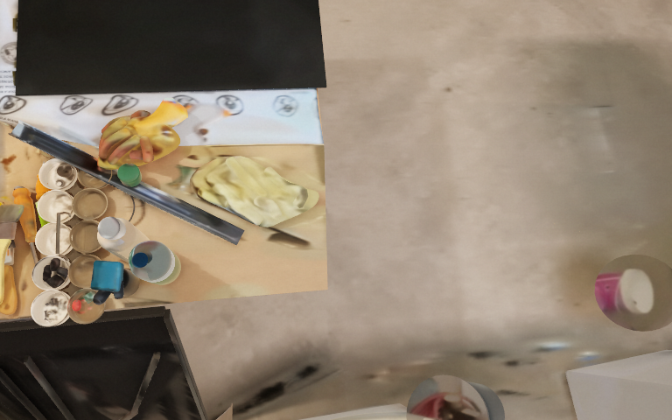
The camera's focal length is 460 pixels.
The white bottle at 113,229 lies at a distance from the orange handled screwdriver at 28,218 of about 32.9cm.
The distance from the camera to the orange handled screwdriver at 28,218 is 99.8cm.
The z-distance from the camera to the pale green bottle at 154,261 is 82.0cm.
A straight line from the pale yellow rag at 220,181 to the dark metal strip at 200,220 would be 10.0cm long.
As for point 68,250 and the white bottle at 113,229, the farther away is point 68,250.
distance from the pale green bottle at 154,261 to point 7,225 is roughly 40.4cm
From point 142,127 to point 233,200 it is 26.1cm.
